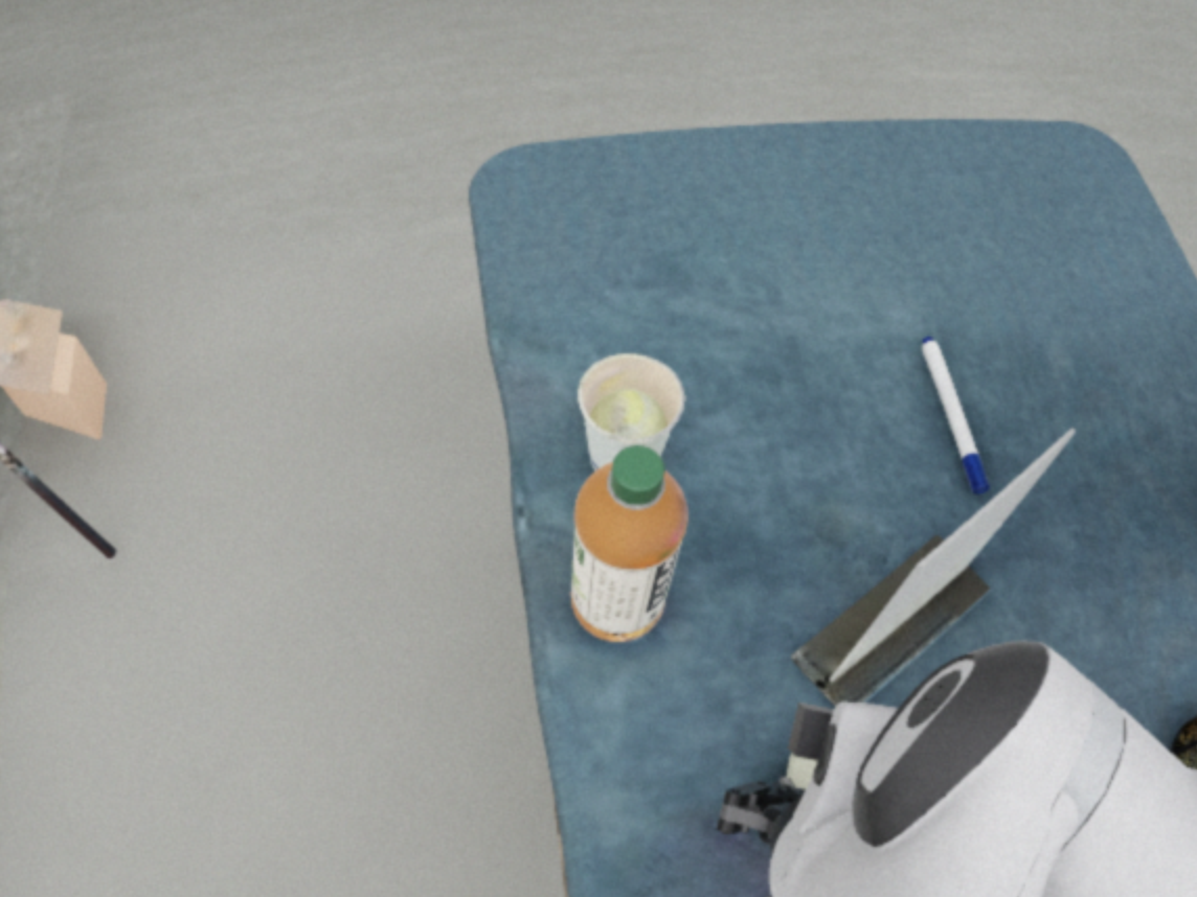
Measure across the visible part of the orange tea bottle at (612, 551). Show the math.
Real size ≈ 6.3 cm
Endpoints: (573, 546), (675, 561)
Size in pixels = sqrt((675 - 573)^2 + (561 - 546)^2) = 103 px
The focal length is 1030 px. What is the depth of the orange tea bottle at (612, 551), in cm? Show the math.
Depth = focal length * real size / size in pixels = 1030 * 6.3 / 103 = 63.0 cm
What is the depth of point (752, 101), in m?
1.94
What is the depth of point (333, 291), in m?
1.80
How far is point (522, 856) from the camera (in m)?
1.40
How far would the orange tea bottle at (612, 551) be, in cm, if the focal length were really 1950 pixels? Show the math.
Depth = focal length * real size / size in pixels = 1950 * 6.3 / 103 = 119.3 cm
